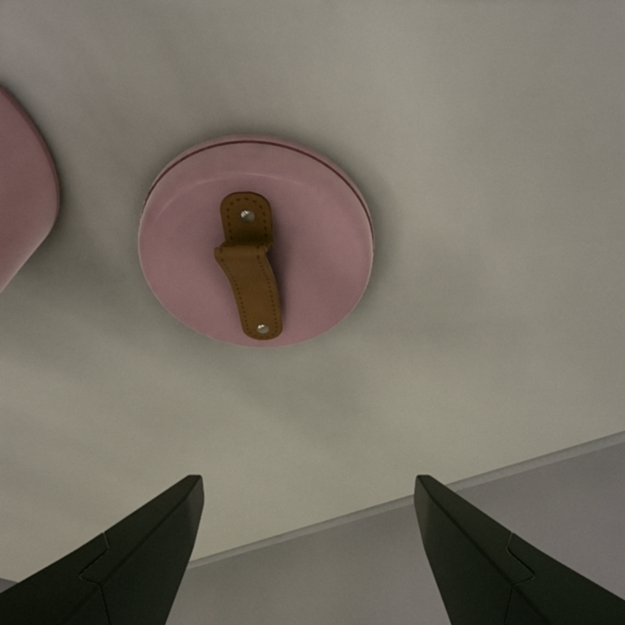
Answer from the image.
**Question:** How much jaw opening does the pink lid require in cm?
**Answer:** Approximately 10.0 cm

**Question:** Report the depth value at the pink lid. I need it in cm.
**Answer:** Approximately 19.1 cm

